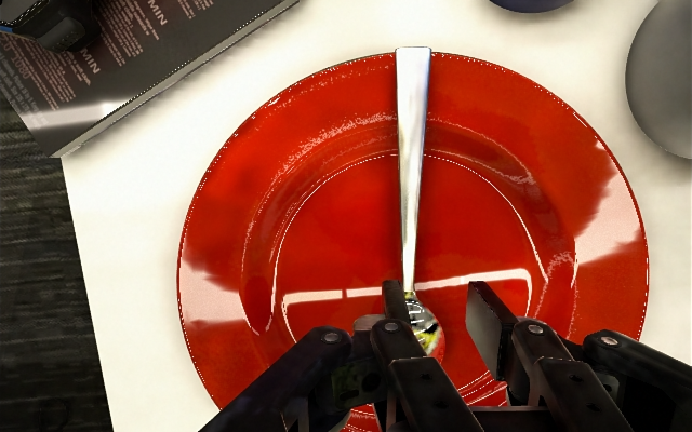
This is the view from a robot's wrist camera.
The metal spoon at column 413, row 126 sits 7.9 inches from the camera.
Of the point at column 39, row 115 and the point at column 200, row 424, the more remote from the camera is the point at column 200, row 424.
From the viewpoint of this photo, the point at column 582, row 257 is 8.6 inches away.
The range from the camera to the point at column 233, row 431 is 3.0 inches.
